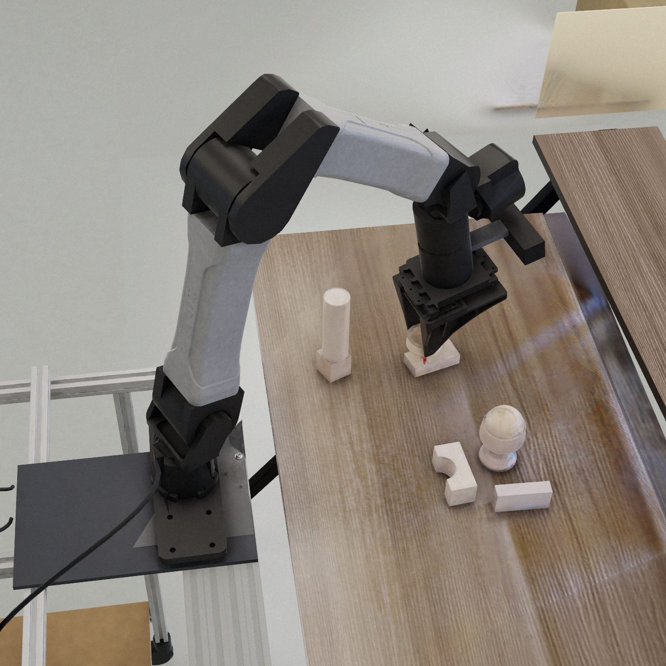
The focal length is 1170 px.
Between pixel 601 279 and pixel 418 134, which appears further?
pixel 601 279

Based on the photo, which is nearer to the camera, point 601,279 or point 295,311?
point 601,279

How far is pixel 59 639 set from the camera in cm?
174.8

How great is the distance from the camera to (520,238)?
1.27 meters

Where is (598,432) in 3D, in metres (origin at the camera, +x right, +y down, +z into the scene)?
(0.303, 0.114, 1.343)

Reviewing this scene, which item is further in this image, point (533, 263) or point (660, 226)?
point (533, 263)

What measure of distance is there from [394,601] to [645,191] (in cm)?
59.7

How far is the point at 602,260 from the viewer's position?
1343 millimetres

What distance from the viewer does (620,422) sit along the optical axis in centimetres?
135.4

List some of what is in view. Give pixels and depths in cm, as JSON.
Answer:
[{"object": "wooden egg cup", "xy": [491, 450], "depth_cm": 127.1}, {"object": "wooden flat block", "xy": [521, 496], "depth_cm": 124.7}, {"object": "wooden cube", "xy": [328, 371], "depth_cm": 137.2}, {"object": "wooden cylinder", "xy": [336, 325], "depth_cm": 132.1}, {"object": "light wooden arch block", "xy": [458, 471], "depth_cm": 126.2}]

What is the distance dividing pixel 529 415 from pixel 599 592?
0.24m

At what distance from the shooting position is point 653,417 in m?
1.35

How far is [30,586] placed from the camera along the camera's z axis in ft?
3.86

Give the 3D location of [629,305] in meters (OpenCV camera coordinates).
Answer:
(0.327, -0.030, 1.294)

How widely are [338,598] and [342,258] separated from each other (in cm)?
50.1

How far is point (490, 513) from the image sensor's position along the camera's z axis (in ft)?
4.14

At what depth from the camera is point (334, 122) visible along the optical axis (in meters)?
1.01

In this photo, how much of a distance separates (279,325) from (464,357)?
0.754 ft
